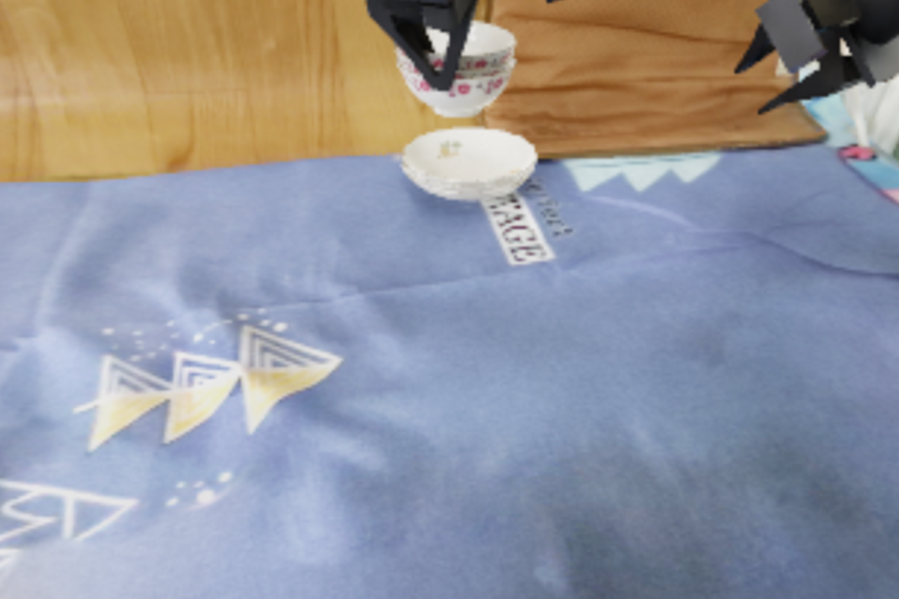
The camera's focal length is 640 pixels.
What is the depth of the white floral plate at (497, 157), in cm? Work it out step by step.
Physical size ~ 11.2 cm
Opposite edges: (403, 158), (533, 158)
Size in the image = 533 - 403 = 130 px
Depth = focal length * physical size / size in the image = 640 * 11.2 / 130 = 55.1 cm
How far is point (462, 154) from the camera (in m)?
0.583
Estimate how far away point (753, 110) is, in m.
0.711
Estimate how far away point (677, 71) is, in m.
0.692
